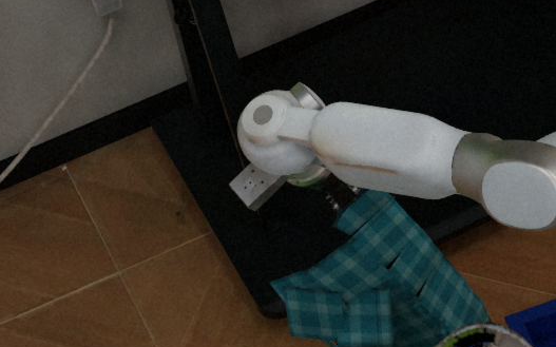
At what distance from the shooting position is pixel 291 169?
3458 millimetres

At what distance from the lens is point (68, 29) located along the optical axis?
4.475 m

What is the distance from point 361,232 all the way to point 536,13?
0.902 meters

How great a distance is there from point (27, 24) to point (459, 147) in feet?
4.159

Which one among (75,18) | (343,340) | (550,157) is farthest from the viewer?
(75,18)

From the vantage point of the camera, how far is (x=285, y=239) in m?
4.422

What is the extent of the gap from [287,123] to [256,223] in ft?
3.403

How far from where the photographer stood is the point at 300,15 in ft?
15.311

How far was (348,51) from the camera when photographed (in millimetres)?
4618

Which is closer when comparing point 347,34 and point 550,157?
point 550,157

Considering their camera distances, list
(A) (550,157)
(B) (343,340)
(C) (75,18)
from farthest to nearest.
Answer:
(C) (75,18), (B) (343,340), (A) (550,157)

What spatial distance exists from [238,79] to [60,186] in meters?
0.513

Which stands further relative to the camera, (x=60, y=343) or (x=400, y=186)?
(x=60, y=343)

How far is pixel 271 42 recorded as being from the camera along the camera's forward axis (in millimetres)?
4686

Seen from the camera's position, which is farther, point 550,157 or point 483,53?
point 483,53

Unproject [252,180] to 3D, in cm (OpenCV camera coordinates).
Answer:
(-3.0, 0.9, 352.6)

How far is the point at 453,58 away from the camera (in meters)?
4.579

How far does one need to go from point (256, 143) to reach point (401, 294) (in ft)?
1.817

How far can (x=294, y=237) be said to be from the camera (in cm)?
442.2

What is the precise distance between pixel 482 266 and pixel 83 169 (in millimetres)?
656

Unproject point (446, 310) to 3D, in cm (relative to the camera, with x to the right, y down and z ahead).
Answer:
(22.5, 18.3, 401.5)

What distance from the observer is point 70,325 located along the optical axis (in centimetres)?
449.2

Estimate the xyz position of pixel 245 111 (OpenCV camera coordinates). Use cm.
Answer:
(-3.7, -7.1, 345.1)
